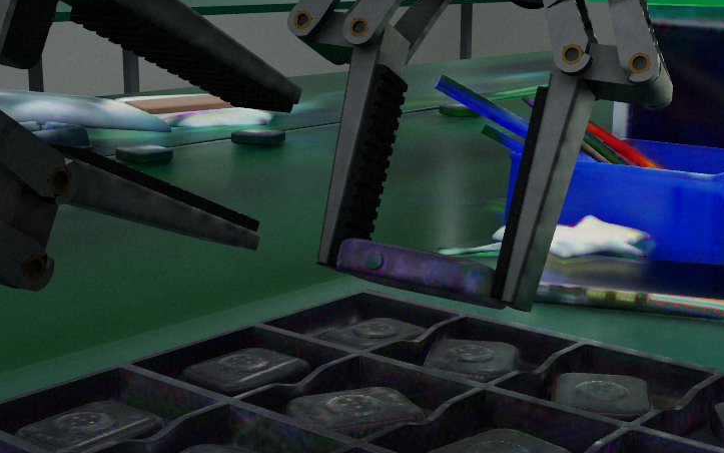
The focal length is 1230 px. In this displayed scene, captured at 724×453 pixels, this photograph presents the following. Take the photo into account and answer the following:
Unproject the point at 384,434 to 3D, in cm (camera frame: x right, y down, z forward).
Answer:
(0.8, 7.3, 43.1)

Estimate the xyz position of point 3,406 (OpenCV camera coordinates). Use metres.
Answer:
(-0.134, 0.067, 0.460)

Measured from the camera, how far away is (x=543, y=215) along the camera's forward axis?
1.159ft

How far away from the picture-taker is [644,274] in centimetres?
68.2

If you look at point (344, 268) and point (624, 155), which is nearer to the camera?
point (344, 268)

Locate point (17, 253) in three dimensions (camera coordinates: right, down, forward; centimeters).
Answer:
(-7.2, 0.6, 25.8)

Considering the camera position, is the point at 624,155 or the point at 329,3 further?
the point at 624,155

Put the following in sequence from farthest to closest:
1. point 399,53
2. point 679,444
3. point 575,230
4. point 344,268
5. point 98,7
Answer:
point 575,230 → point 679,444 → point 399,53 → point 344,268 → point 98,7

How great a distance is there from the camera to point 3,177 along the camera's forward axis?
0.267 metres

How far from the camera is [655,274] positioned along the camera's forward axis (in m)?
0.683

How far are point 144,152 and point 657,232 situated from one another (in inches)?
20.14

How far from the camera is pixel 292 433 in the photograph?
0.440 metres

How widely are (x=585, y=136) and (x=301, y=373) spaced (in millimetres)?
356

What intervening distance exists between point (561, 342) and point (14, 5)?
378 millimetres

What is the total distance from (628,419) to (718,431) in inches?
1.30

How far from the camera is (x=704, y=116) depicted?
822mm

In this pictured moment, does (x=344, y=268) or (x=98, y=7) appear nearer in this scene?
(x=98, y=7)

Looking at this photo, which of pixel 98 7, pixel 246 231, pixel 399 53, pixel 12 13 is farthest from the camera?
pixel 399 53

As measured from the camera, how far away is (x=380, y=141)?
38.3 centimetres

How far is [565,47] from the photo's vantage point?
13.83 inches

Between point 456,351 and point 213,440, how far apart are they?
0.415ft

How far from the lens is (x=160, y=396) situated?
0.486 metres

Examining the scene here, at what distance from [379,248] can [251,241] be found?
0.049 m
